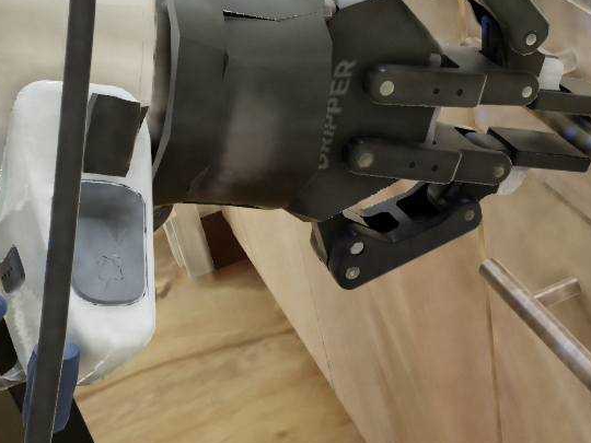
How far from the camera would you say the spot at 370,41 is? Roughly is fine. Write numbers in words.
thirty-one centimetres
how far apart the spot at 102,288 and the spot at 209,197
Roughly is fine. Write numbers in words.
six centimetres
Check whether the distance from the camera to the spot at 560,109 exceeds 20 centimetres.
yes
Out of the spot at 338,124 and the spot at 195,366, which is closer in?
the spot at 338,124
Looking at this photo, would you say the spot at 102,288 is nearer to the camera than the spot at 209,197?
yes
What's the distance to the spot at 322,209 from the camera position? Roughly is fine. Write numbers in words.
thirty-three centimetres
